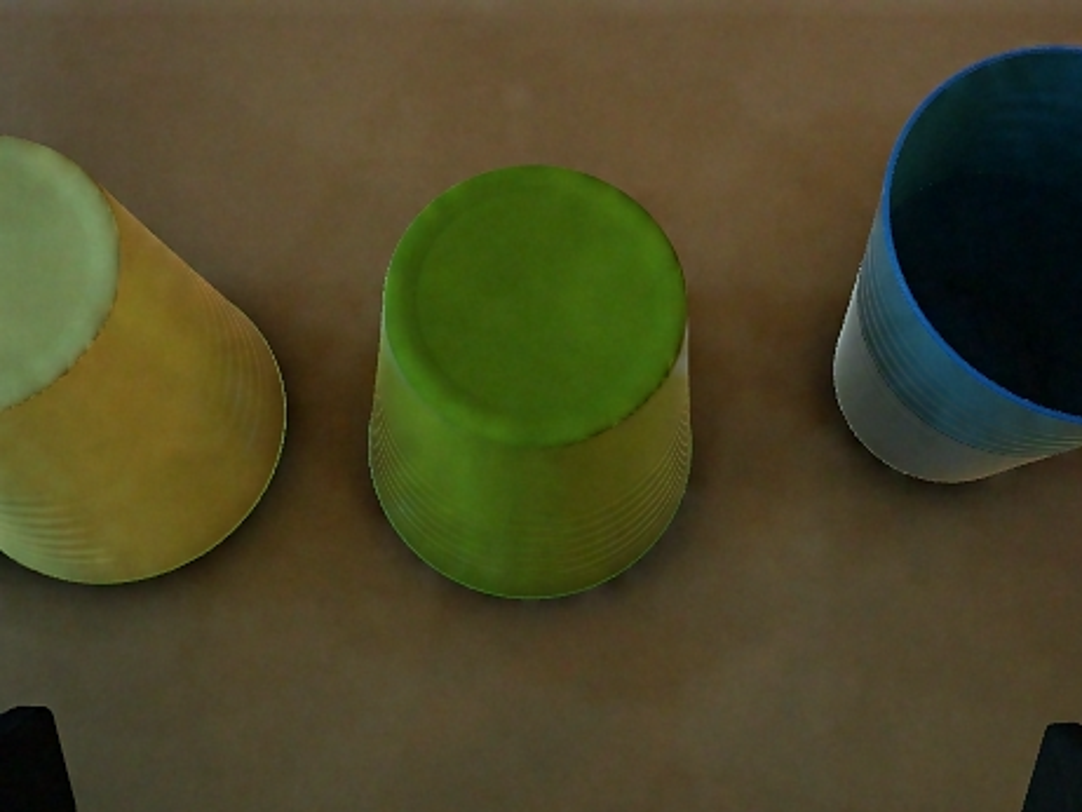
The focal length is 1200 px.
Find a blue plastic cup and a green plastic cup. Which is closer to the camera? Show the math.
Blue plastic cup: at (1022, 313), depth: about 25.3 cm
Green plastic cup: at (517, 273), depth: about 20.7 cm
Depths: 20.7 < 25.3
Answer: green plastic cup
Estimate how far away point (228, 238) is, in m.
0.295
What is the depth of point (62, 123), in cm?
30.1
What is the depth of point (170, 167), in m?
0.299
